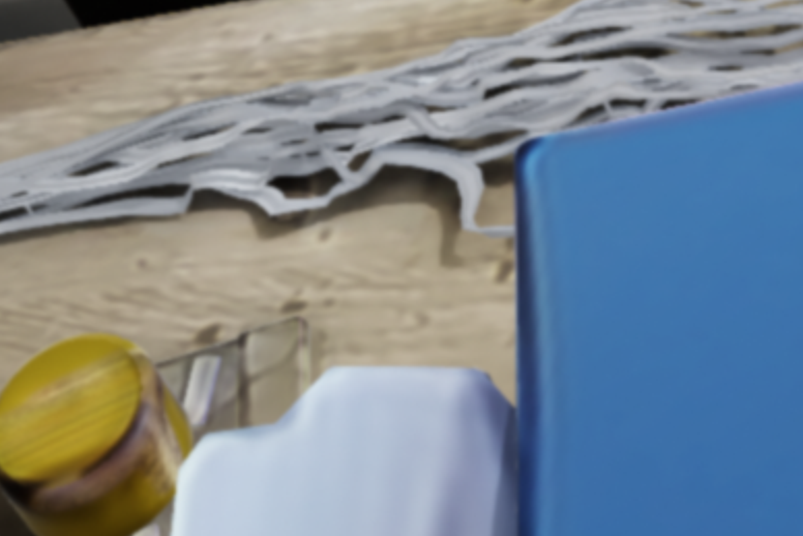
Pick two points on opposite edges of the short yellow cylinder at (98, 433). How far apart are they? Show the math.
Actual span ≈ 5.3 cm
Endpoints: (6, 498), (168, 385)
Span in the image = sqrt((168 - 6)^2 + (498 - 385)^2) = 198 px
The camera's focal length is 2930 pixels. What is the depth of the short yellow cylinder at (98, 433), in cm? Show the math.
Depth = focal length * actual span / span in the image = 2930 * 5.3 / 198 = 78.4 cm
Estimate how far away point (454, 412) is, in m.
0.519
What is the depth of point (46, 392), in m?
0.807
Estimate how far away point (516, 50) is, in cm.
85.2
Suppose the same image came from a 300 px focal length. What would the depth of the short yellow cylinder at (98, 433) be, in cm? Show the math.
Depth = focal length * actual span / span in the image = 300 * 5.3 / 198 = 8.0 cm
